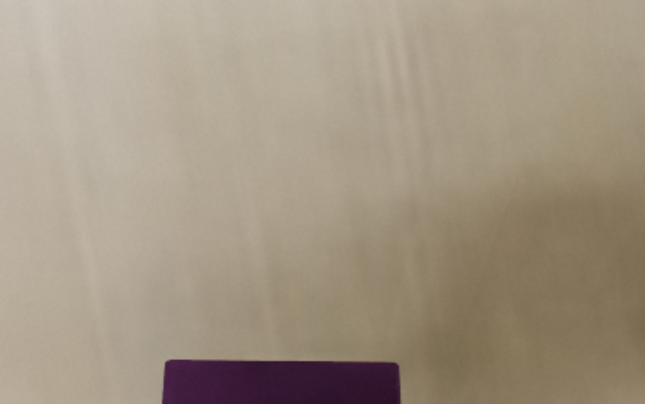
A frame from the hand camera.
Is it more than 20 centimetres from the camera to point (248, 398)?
no

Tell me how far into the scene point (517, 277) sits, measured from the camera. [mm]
290

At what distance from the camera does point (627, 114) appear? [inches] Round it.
11

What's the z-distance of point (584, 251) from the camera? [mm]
291

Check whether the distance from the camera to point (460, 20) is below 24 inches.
yes

